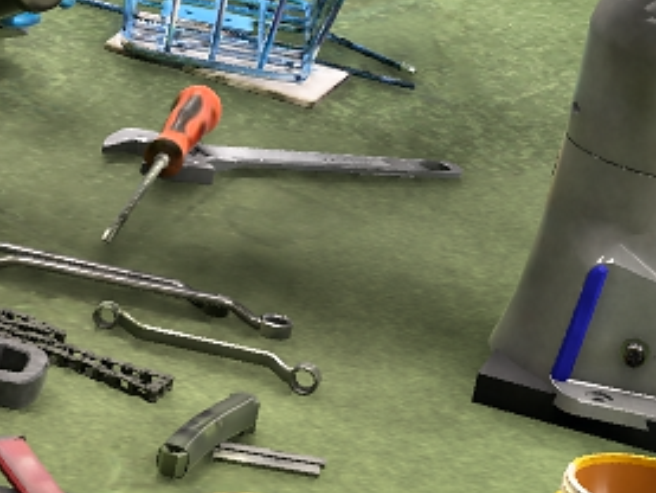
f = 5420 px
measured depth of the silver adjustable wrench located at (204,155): 3.47 m
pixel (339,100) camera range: 3.69 m
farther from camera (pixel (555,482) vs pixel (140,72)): Pixel (140,72)
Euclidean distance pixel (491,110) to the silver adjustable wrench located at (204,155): 0.33 m
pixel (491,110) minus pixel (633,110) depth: 0.60 m
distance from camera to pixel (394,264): 3.39 m
